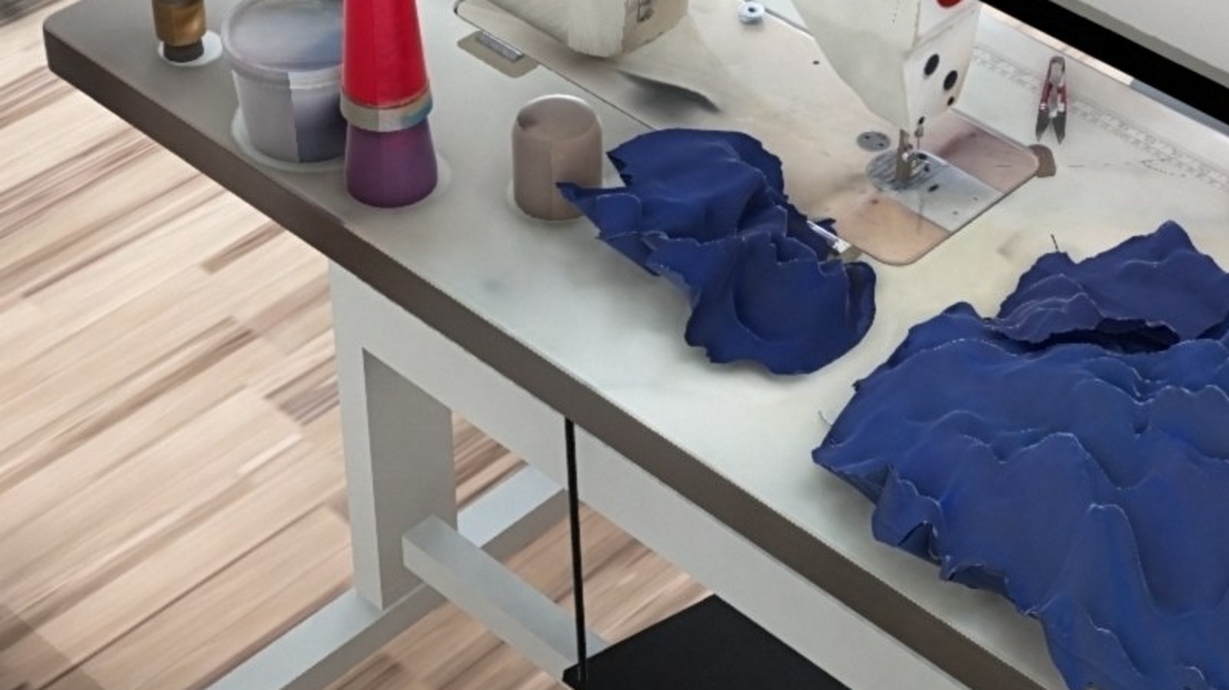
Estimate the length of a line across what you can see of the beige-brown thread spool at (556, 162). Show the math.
Real span ≈ 9.1 cm
Edge pixels: (556, 95), (556, 221)
Span in pixels = 221 − 95 = 126 px
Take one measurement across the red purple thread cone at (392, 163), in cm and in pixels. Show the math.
Real span ≈ 6.6 cm
Edge pixels: (345, 168), (436, 159)
Span in pixels = √((436 − 345)² + (168 − 159)²) = 91 px
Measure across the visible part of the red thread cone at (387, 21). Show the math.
Real span ≈ 5.2 cm
Edge pixels: (343, 21), (418, 21)
Span in pixels = 418 − 343 = 75 px
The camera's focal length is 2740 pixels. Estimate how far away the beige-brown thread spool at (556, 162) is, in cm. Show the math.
Distance from the camera = focal length × real span / span in pixels = 2740 × 9.1 / 126 = 197.9 cm
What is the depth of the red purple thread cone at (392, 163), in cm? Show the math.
Distance from the camera = focal length × real span / span in pixels = 2740 × 6.6 / 91 = 198.7 cm
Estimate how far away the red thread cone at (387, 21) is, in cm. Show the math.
Distance from the camera = focal length × real span / span in pixels = 2740 × 5.2 / 75 = 190.0 cm
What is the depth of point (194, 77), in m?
2.124
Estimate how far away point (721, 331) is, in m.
1.864
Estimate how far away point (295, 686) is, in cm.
258.6
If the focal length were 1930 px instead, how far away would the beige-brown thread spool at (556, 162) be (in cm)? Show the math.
Distance from the camera = focal length × real span / span in pixels = 1930 × 9.1 / 126 = 139.4 cm
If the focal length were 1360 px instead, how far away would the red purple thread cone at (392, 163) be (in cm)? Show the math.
Distance from the camera = focal length × real span / span in pixels = 1360 × 6.6 / 91 = 98.6 cm
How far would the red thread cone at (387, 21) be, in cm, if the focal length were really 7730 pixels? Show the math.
Distance from the camera = focal length × real span / span in pixels = 7730 × 5.2 / 75 = 535.9 cm
